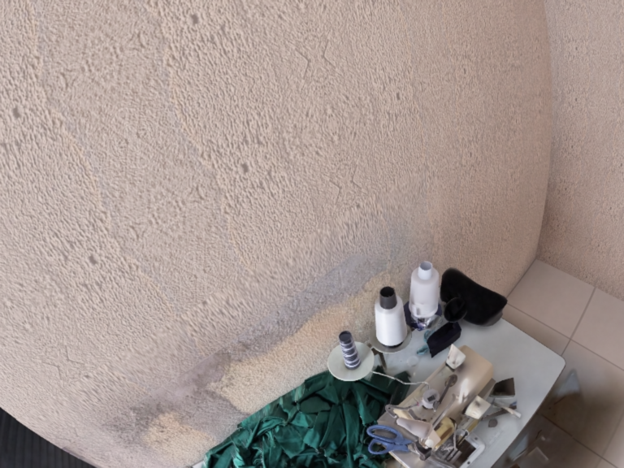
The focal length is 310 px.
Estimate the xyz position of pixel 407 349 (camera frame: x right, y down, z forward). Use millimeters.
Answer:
(301, 365, 912)

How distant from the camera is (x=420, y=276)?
708mm

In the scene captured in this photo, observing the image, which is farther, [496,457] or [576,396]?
[576,396]

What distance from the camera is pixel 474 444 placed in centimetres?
62.6

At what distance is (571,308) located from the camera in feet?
4.743

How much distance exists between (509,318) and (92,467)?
8.866 ft

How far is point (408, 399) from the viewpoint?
0.616 metres

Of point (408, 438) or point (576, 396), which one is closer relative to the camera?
point (408, 438)

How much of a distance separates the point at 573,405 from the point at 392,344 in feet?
4.142

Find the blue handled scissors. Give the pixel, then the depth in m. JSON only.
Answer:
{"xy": [391, 444], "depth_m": 0.601}

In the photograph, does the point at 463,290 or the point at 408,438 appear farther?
the point at 463,290

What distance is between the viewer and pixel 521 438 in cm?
102.4

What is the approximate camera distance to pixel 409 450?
1.916ft

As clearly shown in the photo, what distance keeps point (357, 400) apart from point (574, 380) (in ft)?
4.419

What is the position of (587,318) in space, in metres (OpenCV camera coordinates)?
(1.676, 0.516, 1.336)

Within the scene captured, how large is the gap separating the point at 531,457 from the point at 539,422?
183 millimetres

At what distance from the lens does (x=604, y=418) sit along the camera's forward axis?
86.9 centimetres

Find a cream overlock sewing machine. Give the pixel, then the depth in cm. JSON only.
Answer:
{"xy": [443, 422], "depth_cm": 53.6}

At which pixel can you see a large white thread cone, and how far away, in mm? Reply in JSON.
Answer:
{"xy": [389, 312], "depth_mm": 708}

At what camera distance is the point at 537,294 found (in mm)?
1635
